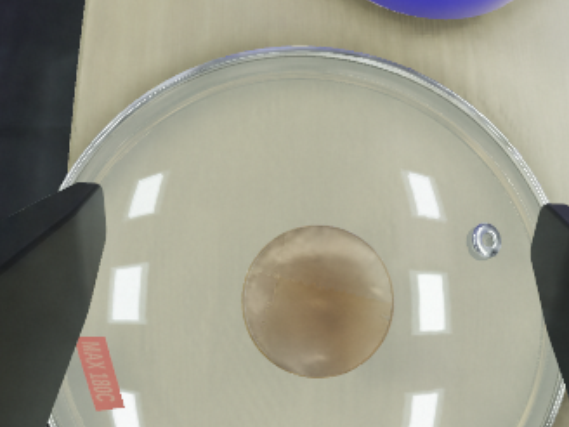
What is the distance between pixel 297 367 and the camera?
15.5 cm

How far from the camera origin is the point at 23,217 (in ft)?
0.30

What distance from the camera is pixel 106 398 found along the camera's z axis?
0.19m

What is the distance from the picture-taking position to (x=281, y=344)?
15.6cm

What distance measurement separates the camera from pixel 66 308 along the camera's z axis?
3.72 inches

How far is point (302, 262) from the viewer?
15.9cm

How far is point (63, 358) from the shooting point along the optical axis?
0.311 feet

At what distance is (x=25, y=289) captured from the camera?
0.08 metres

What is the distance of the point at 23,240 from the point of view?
0.271ft
